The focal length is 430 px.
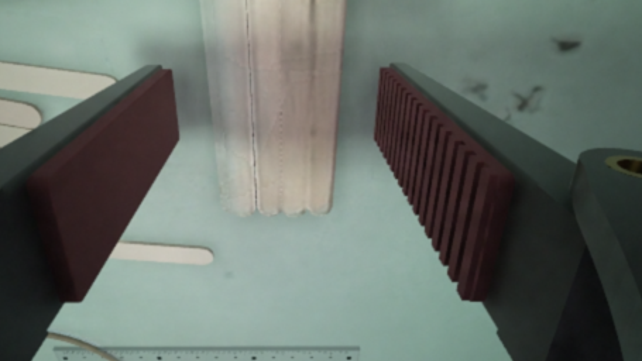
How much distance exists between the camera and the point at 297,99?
141 millimetres

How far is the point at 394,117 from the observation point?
0.346 feet

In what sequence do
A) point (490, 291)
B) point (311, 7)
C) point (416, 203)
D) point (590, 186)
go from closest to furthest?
point (590, 186) < point (490, 291) < point (416, 203) < point (311, 7)

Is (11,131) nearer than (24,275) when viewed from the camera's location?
No

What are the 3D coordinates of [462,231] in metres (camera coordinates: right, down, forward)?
(0.021, 0.008, 0.067)

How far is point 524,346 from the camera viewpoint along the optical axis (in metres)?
0.057

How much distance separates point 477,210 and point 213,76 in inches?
3.98

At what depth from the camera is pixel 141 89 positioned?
93mm

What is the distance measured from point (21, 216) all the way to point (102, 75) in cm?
9.7

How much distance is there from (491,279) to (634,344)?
0.037 m

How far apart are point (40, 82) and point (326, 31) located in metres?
0.096

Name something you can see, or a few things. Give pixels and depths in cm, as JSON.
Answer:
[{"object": "wooden craft stick", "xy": [35, 82], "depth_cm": 13.2}]

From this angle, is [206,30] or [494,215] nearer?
[494,215]

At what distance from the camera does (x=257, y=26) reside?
0.127 meters

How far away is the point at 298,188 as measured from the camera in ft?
0.530

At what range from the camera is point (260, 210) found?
16.7cm

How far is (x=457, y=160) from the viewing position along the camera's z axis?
68 millimetres

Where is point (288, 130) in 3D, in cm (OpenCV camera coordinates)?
(-1.2, -1.8, 14.7)
